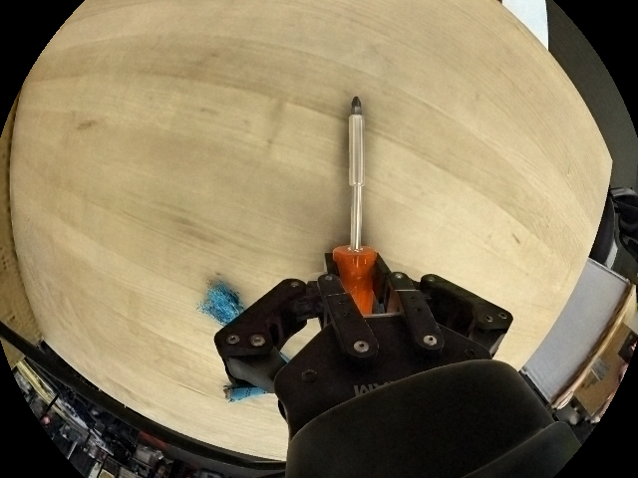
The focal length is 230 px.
Operator: What's the depth of the surface at (166, 412) in this frame? (in centimeters)
Robot: 26.6 cm
Operator: Find the depth of the surface at (127, 113). (in centimeters)
Robot: 12.9 cm
Operator: Distance of the orange screwdriver near (358, 265) from the lens? (in centimeters)
Robot: 14.3 cm
Operator: Can you estimate how far the blue rope near (228, 309) is from the orange screwdriver near (358, 265)? (in centimeters)
Robot: 10.7 cm
Operator: Looking at this photo, what's the depth of the blue rope near (228, 309)? (in centimeters)
Robot: 16.8 cm
Operator: What's the depth to the surface at (166, 141)? (in centimeters)
Robot: 14.2 cm
Operator: In terms of depth, which comes first from the camera: the surface at (327, 88) or the surface at (540, 244)?
Robot: the surface at (327, 88)
